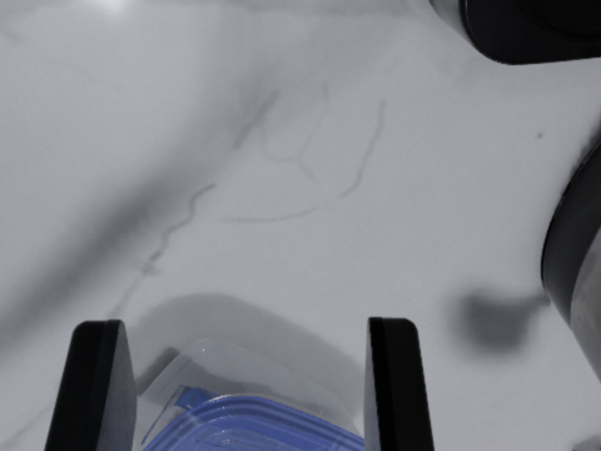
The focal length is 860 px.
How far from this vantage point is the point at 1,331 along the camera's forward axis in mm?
445

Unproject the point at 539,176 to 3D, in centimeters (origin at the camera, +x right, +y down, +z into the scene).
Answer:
(13.7, -2.8, 49.1)

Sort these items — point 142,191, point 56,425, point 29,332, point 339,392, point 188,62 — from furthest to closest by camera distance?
point 339,392, point 29,332, point 142,191, point 188,62, point 56,425

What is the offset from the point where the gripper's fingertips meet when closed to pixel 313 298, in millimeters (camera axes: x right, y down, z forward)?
(15, 24, 372)

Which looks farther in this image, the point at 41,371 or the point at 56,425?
the point at 41,371

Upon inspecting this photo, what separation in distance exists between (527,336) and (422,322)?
83 millimetres

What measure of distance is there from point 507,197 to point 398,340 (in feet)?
1.311

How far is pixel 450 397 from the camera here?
1.892 ft

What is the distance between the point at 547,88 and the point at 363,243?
0.426 ft

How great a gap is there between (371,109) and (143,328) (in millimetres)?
172

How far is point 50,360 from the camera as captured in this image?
0.464 metres

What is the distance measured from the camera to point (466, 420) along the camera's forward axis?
1.952 feet

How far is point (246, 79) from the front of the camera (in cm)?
40.6

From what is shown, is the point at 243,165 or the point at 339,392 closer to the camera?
the point at 243,165

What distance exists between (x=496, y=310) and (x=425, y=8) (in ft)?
0.703

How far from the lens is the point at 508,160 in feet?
1.572

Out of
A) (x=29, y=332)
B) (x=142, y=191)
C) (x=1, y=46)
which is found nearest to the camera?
(x=1, y=46)

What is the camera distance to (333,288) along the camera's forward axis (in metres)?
0.494

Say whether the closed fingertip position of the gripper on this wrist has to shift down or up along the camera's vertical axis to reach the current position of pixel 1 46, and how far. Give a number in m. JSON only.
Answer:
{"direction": "up", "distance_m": 0.095}

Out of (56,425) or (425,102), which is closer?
(56,425)

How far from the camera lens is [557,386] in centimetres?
60.3

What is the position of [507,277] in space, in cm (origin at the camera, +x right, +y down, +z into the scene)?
(12.8, 3.2, 52.9)

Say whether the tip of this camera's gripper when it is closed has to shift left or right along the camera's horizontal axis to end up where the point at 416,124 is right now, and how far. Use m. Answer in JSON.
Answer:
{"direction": "right", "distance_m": 0.068}

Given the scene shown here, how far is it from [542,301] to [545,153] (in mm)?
113

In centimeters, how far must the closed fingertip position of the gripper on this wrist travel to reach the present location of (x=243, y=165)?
31.5

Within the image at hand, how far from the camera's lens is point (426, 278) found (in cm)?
51.0

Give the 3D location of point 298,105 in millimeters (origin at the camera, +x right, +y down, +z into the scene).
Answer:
(-1, -59, 422)
